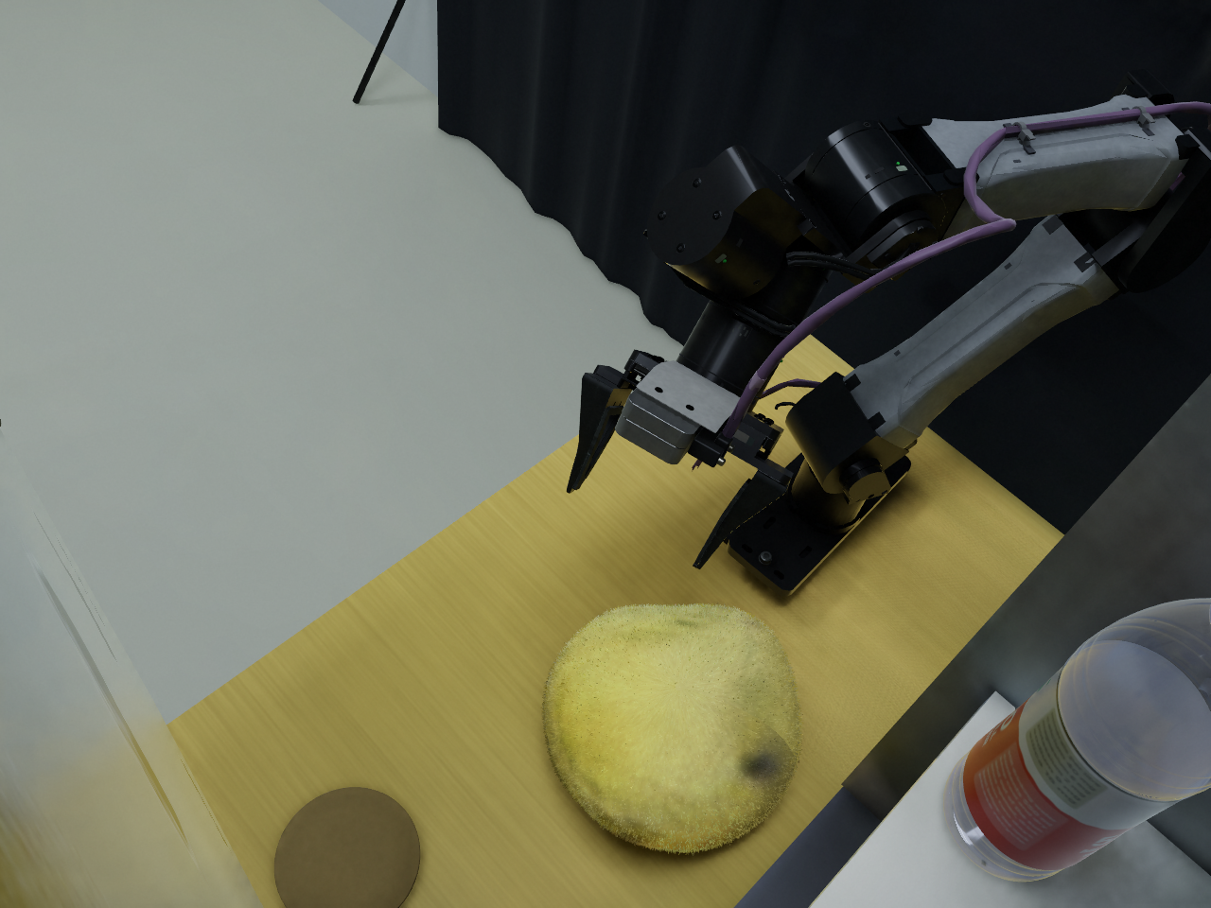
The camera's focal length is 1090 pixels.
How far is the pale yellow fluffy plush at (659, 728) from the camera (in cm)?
79.6
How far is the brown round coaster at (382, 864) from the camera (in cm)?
76.8
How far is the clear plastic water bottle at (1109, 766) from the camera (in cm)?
39.3
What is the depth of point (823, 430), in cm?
85.5
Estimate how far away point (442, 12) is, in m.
2.162
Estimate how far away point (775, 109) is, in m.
1.617
